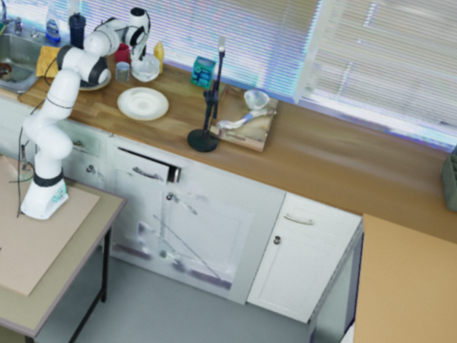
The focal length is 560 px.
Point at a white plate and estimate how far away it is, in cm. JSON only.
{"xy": [151, 102], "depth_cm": 286.9}
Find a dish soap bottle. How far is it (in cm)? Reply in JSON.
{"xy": [54, 23], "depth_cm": 305.7}
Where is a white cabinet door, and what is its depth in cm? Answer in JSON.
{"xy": [217, 238], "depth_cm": 288.9}
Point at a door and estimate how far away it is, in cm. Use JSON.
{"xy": [283, 272], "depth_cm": 290.7}
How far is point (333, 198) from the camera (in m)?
2.549
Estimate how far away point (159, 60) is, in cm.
301.8
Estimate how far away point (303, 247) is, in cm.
274.4
